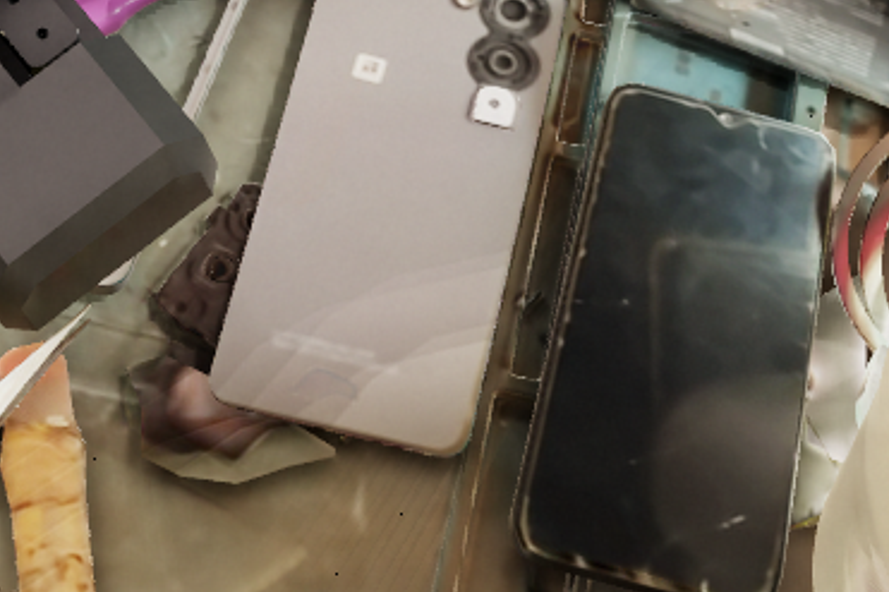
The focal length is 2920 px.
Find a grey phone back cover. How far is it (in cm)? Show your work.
Location: (355, 284)
Edge pixels: (268, 166), (517, 226)
Apparent span = √((517 − 268)² + (226 − 166)²) = 256 px
Physical span ≈ 7.2 cm
Depth = focal length × physical span / apparent span = 2920 × 7.2 / 256 = 82.1 cm
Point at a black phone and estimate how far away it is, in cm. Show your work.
Location: (717, 439)
Edge pixels: (554, 319), (809, 377)
Apparent span = √((809 − 554)² + (377 − 319)²) = 262 px
Physical span ≈ 7.2 cm
Depth = focal length × physical span / apparent span = 2920 × 7.2 / 262 = 80.2 cm
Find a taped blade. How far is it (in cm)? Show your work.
Location: (68, 574)
Edge pixels: (14, 557), (90, 551)
Apparent span = √((90 − 14)² + (557 − 551)²) = 76 px
Physical span ≈ 2.0 cm
Depth = focal length × physical span / apparent span = 2920 × 2.0 / 76 = 76.8 cm
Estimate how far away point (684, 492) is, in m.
0.775
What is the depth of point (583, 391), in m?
0.788
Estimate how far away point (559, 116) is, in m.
0.856
